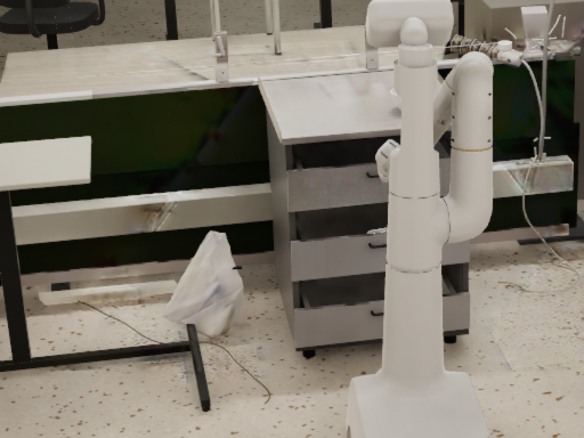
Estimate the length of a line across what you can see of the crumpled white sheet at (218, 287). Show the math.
Actual size ≈ 23.2 cm
Opposite edges: (185, 270), (245, 302)
Size in the image = √((245 − 185)² + (302 − 270)²) = 68 px
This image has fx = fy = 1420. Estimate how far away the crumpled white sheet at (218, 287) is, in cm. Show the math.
Depth = focal length × actual size / size in the image = 1420 × 23.2 / 68 = 484.5 cm
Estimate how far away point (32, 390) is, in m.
4.641
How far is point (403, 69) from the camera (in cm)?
374.6
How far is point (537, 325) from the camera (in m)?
4.896
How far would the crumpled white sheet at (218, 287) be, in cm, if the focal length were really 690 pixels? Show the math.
Depth = focal length × actual size / size in the image = 690 × 23.2 / 68 = 235.4 cm
